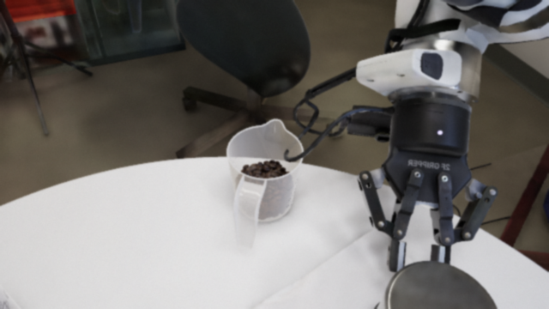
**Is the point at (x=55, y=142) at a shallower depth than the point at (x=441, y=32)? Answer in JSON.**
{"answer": false}

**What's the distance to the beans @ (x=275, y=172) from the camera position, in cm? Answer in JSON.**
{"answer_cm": 50.6}

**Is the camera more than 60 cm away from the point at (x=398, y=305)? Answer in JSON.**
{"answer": false}

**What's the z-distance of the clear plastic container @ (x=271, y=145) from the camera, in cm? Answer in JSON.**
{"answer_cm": 50.9}

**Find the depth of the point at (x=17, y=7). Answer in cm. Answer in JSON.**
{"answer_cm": 176.4}

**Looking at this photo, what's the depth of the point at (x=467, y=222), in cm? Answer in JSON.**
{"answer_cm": 41.0}

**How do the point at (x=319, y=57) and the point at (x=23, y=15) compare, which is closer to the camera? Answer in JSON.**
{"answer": "point at (x=23, y=15)"}

